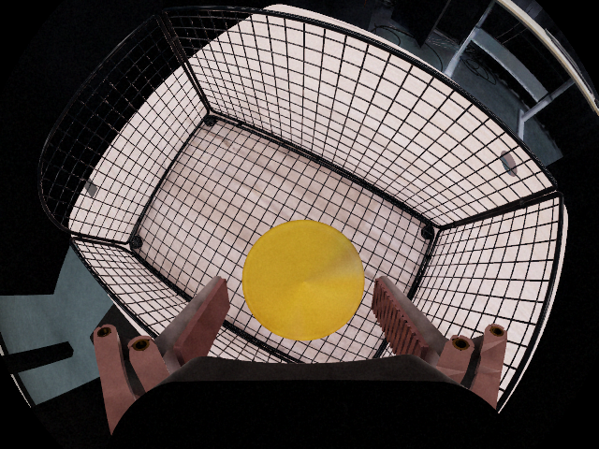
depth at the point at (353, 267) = 10.4 centimeters
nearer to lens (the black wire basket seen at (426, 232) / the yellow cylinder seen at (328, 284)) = The yellow cylinder
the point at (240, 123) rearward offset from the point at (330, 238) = 13.7 centimeters
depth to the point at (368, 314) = 20.7 centimeters
